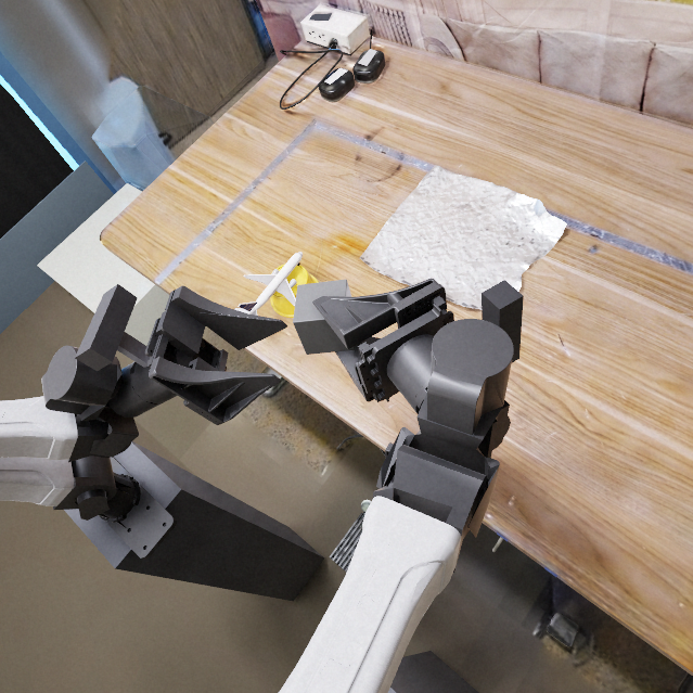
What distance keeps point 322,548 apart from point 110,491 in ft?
3.08

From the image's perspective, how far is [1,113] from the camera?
189.6 cm

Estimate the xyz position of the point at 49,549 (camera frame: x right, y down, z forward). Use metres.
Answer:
(-0.950, 0.648, 1.746)

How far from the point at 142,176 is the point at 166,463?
1.61 metres

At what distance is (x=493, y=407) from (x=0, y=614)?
1903mm

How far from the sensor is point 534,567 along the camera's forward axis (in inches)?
55.63

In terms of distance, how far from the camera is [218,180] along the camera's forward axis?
1116mm

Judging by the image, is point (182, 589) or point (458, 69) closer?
point (458, 69)

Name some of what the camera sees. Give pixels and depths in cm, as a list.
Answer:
- dark grey cube [309,332]: 54.2 cm
- aluminum foil [505,229]: 90.0 cm

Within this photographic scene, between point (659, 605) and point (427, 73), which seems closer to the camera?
point (659, 605)

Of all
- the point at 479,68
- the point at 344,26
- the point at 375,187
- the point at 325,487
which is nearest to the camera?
the point at 375,187

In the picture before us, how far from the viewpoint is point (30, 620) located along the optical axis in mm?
1651

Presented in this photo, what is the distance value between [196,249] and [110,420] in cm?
49.5

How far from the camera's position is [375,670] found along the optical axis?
300mm

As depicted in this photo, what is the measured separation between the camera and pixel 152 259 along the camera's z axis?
105.4 cm

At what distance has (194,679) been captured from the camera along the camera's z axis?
1473 millimetres

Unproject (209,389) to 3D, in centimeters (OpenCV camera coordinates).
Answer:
(-14.0, 4.4, 56.0)

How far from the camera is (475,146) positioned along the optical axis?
1.00 m
